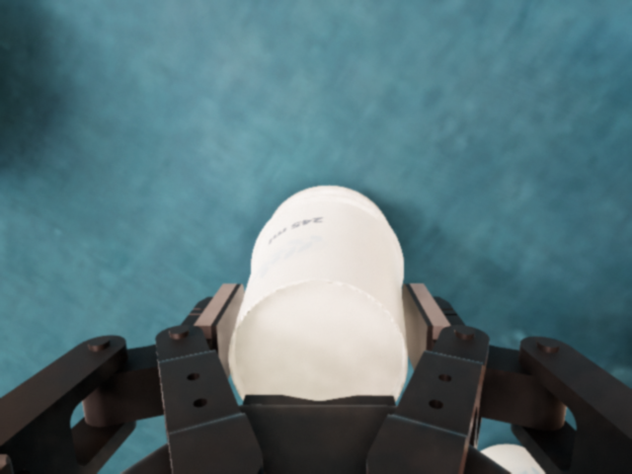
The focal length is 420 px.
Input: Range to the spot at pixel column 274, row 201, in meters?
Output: 0.241 m
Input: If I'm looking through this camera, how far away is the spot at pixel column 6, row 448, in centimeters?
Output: 7.3 cm
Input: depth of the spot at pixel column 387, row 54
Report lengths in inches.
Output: 8.7 in
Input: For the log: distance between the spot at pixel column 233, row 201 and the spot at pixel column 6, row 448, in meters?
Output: 0.178 m
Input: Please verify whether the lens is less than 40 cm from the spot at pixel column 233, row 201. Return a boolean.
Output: true
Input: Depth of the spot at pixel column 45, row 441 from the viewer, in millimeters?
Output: 82 mm
